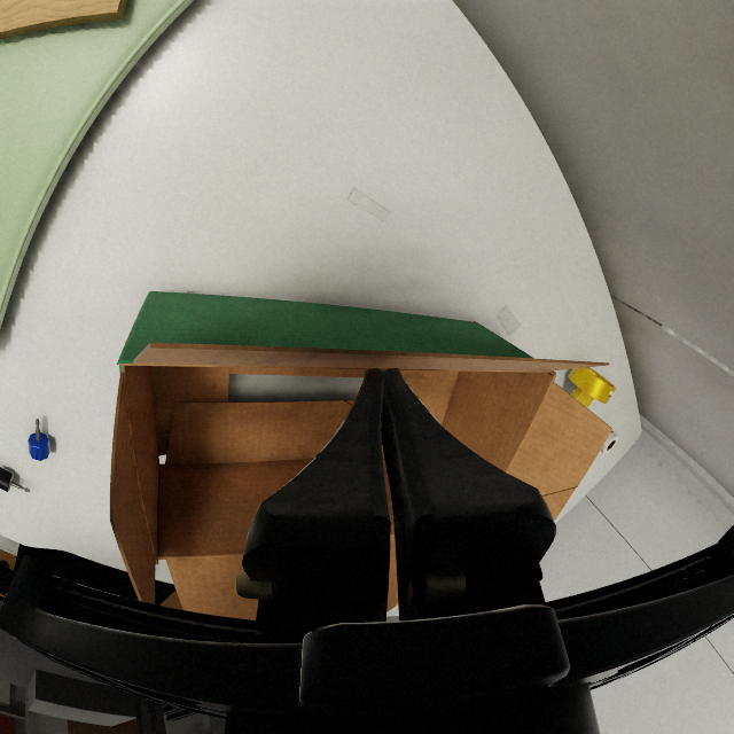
* **the blue plug near (36, 443) depth estimate:** 197mm
* **the spot at (564, 405)/the spot at (557, 578) closer to camera:** The spot at (564, 405)
* **range to the spot at (446, 329):** 244mm
* **direct distance the blue plug near (36, 443)–the spot at (564, 405):** 370mm
* **nearer to lens (the spot at (328, 426) / the spot at (202, 54)):** The spot at (202, 54)
* **camera-to-spot at (34, 237) distance:** 151mm
